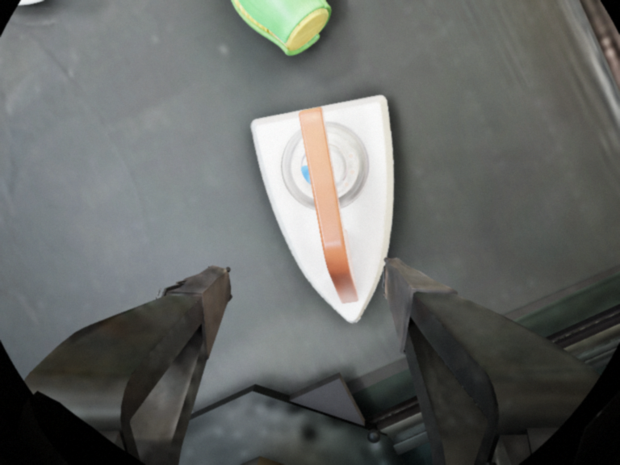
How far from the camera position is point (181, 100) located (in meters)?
0.273

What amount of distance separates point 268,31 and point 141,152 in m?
0.107

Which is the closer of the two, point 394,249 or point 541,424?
point 541,424

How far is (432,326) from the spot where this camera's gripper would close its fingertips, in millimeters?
57

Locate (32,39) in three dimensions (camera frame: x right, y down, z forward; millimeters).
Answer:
(-165, -115, 274)

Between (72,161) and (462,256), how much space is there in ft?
0.802

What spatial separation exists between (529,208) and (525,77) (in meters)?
0.073

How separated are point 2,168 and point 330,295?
0.219m

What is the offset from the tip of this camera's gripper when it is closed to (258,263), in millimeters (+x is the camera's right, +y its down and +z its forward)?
(-31, 6, 123)

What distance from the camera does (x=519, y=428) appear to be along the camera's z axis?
0.085m

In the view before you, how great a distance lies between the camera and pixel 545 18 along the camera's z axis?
0.251 metres

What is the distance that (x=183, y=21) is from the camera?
10.47 inches

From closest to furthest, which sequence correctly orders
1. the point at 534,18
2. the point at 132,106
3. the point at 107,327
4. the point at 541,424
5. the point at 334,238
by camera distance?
the point at 541,424, the point at 107,327, the point at 334,238, the point at 534,18, the point at 132,106

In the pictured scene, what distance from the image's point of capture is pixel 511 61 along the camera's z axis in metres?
0.256

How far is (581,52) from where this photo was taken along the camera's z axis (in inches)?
9.93

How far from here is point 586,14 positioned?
250 millimetres

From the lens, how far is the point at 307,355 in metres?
0.292

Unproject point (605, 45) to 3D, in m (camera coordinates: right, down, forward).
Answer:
(0.161, -0.102, 0.252)

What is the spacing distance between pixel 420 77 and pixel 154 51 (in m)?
0.155

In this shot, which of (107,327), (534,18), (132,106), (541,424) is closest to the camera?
(541,424)

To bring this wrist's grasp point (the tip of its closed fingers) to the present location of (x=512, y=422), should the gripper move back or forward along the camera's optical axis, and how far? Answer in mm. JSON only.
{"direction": "back", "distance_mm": 78}

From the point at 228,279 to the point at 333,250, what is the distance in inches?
2.34

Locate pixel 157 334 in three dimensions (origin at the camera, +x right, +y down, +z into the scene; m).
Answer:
(-0.035, 0.024, 0.106)

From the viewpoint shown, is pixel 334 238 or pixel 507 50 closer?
pixel 334 238

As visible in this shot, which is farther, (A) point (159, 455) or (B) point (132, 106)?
(B) point (132, 106)

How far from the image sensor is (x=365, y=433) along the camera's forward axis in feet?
0.901

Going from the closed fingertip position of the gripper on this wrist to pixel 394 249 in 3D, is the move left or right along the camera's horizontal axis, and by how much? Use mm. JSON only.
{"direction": "right", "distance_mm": 52}
